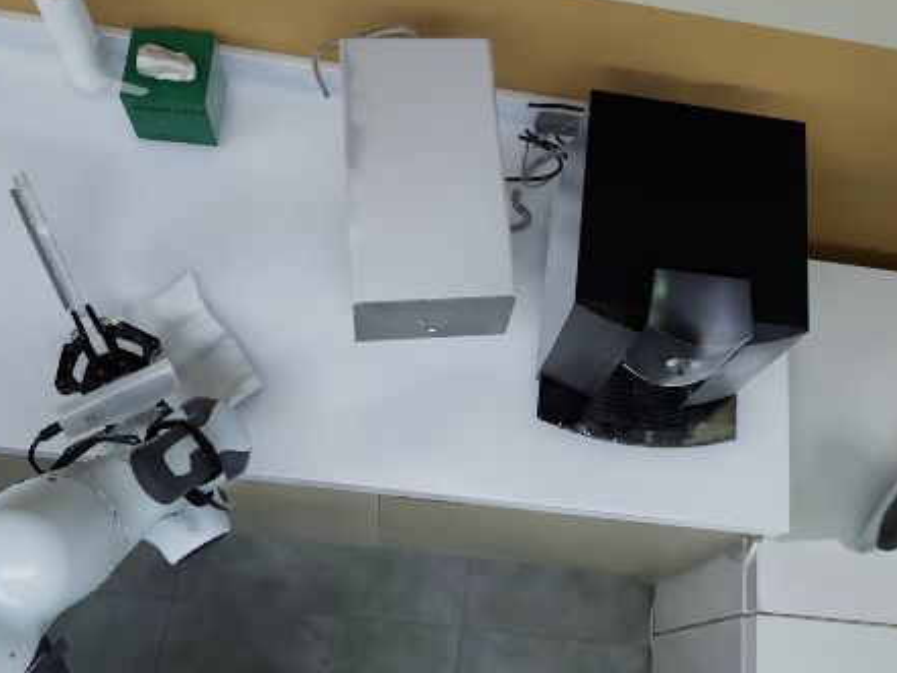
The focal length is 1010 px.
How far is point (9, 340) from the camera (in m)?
1.346
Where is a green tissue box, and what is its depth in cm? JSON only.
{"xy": [190, 80], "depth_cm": 139.6}
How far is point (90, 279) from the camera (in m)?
1.394
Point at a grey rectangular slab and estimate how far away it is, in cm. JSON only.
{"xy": [27, 196], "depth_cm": 116.6}
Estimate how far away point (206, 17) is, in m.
1.445
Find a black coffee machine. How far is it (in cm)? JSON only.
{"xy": [680, 247], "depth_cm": 120.1}
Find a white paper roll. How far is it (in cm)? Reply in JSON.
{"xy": [86, 49], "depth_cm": 140.2}
